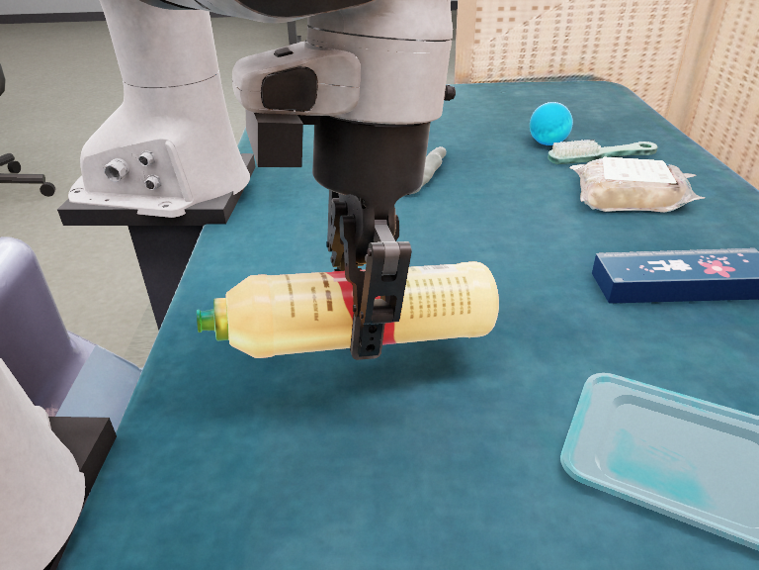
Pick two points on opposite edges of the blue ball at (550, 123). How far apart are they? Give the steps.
True span ≈ 6.1 cm
Endpoints: (529, 123), (572, 123)
Span in the image = 572 - 529 = 43 px
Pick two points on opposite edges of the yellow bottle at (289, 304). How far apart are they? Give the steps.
True span ≈ 5.6 cm
Endpoints: (288, 274), (292, 353)
Span in the image = √((292 - 288)² + (353 - 274)²) = 79 px
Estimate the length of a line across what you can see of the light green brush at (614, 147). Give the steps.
True span ≈ 16.5 cm
Endpoints: (548, 154), (656, 144)
Span in the image = √((656 - 548)² + (154 - 144)²) = 108 px
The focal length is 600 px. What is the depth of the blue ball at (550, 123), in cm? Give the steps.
Distance from the camera = focal length × true span / span in the image = 600 × 6.1 / 43 = 85.1 cm
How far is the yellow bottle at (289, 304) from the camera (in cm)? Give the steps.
Distance from the camera = focal length × true span / span in the image = 600 × 5.6 / 79 = 42.5 cm
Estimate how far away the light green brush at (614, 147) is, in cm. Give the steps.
Distance from the camera = focal length × true span / span in the image = 600 × 16.5 / 108 = 91.7 cm
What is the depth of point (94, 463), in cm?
41.7
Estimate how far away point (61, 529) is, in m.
0.36
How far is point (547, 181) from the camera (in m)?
0.80
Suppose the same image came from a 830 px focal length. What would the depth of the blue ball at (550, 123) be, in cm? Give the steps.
Distance from the camera = focal length × true span / span in the image = 830 × 6.1 / 43 = 117.7 cm
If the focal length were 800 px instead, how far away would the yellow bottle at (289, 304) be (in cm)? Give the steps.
Distance from the camera = focal length × true span / span in the image = 800 × 5.6 / 79 = 56.7 cm
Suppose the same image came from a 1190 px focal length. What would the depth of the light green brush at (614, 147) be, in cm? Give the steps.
Distance from the camera = focal length × true span / span in the image = 1190 × 16.5 / 108 = 181.8 cm
